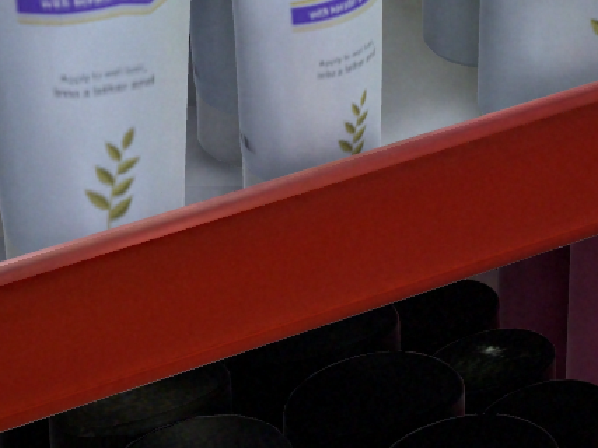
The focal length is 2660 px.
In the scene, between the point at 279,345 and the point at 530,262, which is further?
the point at 530,262

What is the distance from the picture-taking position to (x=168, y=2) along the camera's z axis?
0.671 m

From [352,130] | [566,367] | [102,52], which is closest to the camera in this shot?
[102,52]

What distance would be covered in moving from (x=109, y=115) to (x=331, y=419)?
195 millimetres

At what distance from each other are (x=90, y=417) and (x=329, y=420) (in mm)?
76

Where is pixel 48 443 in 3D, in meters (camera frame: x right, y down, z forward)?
(-0.083, 0.073, 0.880)

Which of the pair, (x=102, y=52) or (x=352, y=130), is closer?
(x=102, y=52)

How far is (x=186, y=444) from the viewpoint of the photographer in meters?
0.825

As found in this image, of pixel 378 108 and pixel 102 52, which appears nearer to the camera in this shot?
pixel 102 52

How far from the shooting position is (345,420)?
83.5 centimetres

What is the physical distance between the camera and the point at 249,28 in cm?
70.2

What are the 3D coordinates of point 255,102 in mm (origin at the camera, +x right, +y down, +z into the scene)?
(-12, -33, 717)

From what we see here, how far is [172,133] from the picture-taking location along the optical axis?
0.689 meters

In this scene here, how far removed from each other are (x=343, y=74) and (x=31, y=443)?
0.744ft

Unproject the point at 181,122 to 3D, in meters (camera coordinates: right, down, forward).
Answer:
(-0.031, -0.026, 0.693)

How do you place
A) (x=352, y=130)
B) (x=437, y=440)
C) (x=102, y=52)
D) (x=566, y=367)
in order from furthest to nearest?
(x=566, y=367) > (x=437, y=440) > (x=352, y=130) > (x=102, y=52)

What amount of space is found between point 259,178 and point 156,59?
7.1cm

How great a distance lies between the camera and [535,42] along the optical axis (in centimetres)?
76.3

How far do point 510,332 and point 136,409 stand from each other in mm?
162

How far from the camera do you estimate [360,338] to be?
870 mm

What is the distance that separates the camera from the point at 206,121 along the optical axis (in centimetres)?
77.0

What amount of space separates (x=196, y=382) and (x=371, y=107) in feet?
0.530

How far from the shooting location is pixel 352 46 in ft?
2.330
